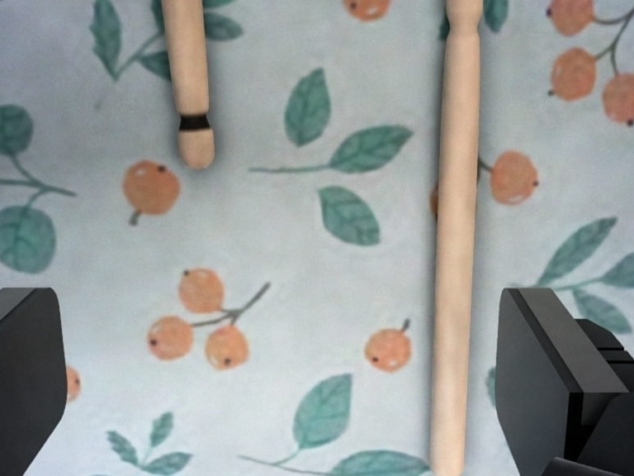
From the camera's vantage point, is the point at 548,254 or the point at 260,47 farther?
the point at 548,254

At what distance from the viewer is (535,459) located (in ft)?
0.333

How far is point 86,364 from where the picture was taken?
385mm

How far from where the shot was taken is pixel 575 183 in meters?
0.363

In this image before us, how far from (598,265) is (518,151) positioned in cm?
6.9

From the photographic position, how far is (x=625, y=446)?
0.074 metres

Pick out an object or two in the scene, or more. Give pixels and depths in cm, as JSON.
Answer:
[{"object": "wooden dowel", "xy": [444, 449], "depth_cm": 38.2}]

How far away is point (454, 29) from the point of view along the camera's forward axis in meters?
0.333

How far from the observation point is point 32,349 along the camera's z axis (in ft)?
0.378

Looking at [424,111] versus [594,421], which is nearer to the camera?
[594,421]

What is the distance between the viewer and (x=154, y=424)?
395mm

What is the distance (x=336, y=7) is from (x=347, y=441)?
8.19 inches

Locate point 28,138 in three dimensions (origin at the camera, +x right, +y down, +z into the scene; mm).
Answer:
(-127, -44, 355)

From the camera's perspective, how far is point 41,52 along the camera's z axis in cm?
34.5

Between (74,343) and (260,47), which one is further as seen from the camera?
(74,343)

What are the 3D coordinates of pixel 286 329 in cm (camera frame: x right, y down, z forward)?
(-1.4, 4.4, 38.2)

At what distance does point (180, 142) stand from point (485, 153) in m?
0.136

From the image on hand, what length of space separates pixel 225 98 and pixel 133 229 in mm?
74
